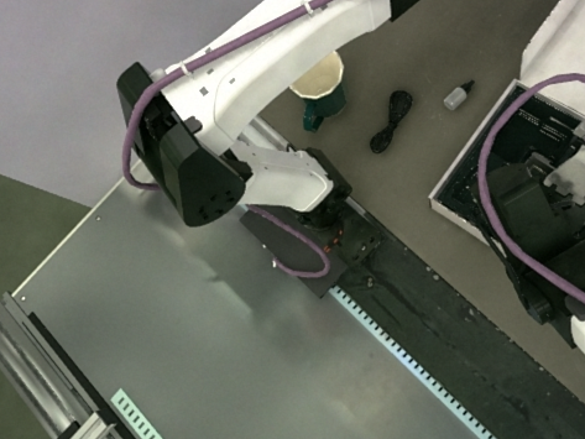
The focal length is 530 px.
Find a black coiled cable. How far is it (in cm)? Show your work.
Location: (405, 95)
Edge pixels: (377, 154), (405, 91)
Span in pixels = sqrt((405 - 377)**2 + (154 - 91)**2) = 69 px
Actual span ~ 11.4 cm
Distance = focal length * actual span / span in pixels = 530 * 11.4 / 69 = 87.6 cm
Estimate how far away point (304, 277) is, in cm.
80.2
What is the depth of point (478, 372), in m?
0.743
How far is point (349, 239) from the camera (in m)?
0.796
